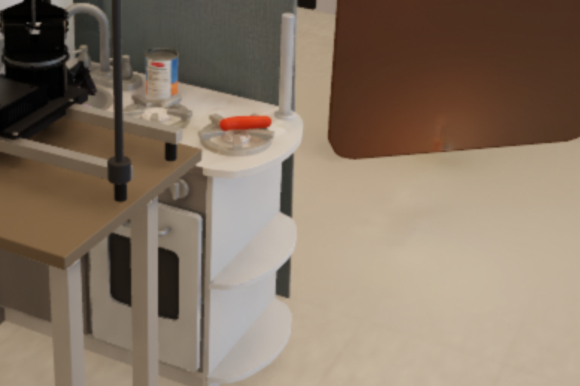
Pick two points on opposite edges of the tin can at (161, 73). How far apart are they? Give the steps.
True size ≈ 10.4 cm
Edge pixels: (161, 47), (161, 97)
Apparent size = 97 - 47 = 50 px
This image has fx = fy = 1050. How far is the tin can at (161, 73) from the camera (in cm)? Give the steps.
Distance = focal length · true size / apparent size = 1050 · 10.4 / 50 = 218.4 cm
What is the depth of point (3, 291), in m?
2.123
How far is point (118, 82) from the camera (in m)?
1.394
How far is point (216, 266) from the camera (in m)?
1.911
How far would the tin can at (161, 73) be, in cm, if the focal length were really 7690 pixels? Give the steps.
Distance = focal length · true size / apparent size = 7690 · 10.4 / 50 = 1599.5 cm
